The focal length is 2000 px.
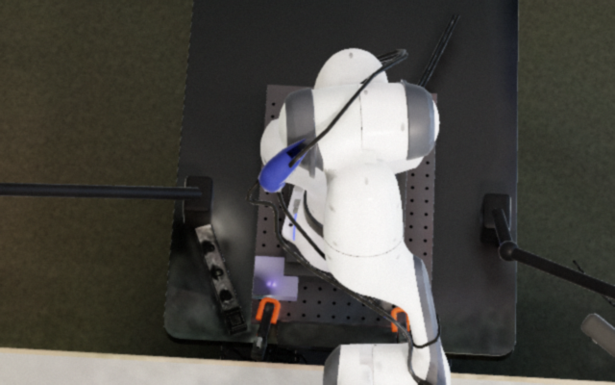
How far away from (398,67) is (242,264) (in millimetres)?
476

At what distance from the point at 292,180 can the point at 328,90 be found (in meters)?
0.36

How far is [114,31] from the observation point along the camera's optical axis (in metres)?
4.48

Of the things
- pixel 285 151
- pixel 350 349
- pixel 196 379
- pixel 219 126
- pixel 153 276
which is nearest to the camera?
pixel 285 151

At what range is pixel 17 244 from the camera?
4.25 metres

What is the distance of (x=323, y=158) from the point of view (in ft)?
8.93

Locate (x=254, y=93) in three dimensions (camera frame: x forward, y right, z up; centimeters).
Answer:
(357.9, -9.5, 17.6)

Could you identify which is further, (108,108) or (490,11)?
(108,108)

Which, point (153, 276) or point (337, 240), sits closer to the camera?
point (337, 240)

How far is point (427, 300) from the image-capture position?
110.39 inches

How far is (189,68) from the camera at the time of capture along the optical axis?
360.1cm

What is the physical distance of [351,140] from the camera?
8.906 feet

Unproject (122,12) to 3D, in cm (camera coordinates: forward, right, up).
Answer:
(450.5, -41.6, 40.3)

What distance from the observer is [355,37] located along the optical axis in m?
3.63

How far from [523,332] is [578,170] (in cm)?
40.3

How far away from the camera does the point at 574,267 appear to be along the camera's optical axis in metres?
4.24

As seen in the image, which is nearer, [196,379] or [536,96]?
[196,379]

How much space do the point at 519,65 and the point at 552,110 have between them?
0.13 metres

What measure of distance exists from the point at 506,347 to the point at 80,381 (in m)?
0.71

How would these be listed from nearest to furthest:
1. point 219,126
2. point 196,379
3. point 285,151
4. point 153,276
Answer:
1. point 285,151
2. point 196,379
3. point 219,126
4. point 153,276

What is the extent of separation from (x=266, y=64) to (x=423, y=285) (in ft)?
3.02

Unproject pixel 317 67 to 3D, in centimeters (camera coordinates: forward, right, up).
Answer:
(360.5, 1.8, 22.4)

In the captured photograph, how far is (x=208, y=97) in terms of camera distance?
3575 millimetres
